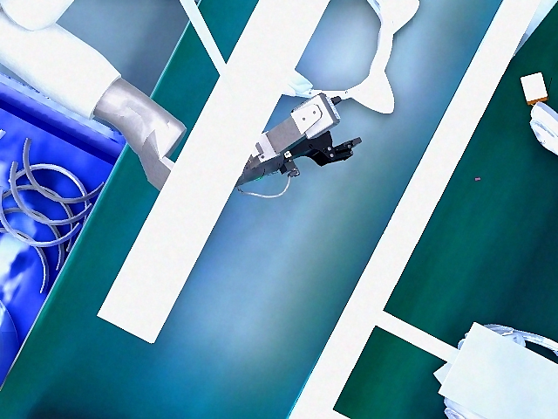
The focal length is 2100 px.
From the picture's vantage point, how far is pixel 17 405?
3093mm

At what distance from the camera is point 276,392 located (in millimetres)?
3082

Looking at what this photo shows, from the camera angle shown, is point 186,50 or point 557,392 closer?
point 557,392

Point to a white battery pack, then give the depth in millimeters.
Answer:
[537, 91], 3089 millimeters

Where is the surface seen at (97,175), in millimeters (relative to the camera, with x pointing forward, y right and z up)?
(3579, -310, 57)

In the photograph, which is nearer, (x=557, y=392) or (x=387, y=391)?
(x=557, y=392)

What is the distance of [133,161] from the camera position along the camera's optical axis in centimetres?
310.5

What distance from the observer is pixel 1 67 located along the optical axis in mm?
3855

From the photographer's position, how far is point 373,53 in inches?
122.09

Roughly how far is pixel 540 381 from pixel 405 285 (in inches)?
19.78

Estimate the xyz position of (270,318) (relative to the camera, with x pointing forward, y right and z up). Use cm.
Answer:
(308.7, -1.2, -16.0)

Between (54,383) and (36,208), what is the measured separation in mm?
557

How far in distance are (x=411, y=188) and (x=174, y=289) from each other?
33.6 cm

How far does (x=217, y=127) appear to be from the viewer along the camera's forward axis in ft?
6.860

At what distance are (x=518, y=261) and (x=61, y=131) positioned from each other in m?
1.081

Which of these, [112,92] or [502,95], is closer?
[112,92]

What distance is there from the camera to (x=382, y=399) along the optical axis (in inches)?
121.26

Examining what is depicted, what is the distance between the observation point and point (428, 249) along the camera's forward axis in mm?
3088
